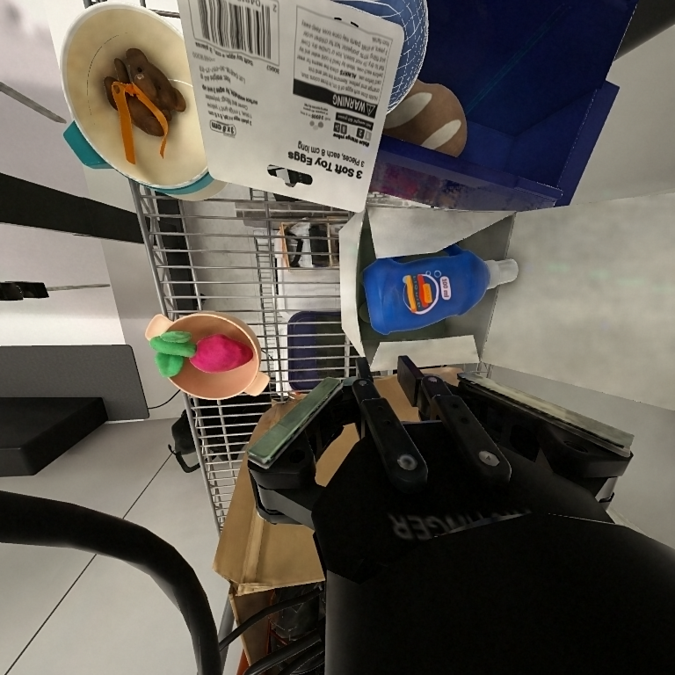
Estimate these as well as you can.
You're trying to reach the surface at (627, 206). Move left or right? Right.
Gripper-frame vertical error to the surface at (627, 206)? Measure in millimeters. 114 millimeters up.
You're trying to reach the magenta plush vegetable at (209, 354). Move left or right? Left.
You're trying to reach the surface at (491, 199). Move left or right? Right.
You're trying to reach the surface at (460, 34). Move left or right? Right.
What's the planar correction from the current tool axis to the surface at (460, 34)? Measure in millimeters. 71 millimeters right; 265 millimeters up.
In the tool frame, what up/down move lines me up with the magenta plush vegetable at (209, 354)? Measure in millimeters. 29 millimeters down.
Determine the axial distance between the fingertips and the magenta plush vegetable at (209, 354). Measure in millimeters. 96 millimeters.
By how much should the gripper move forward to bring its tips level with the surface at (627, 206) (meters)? 0.008 meters.
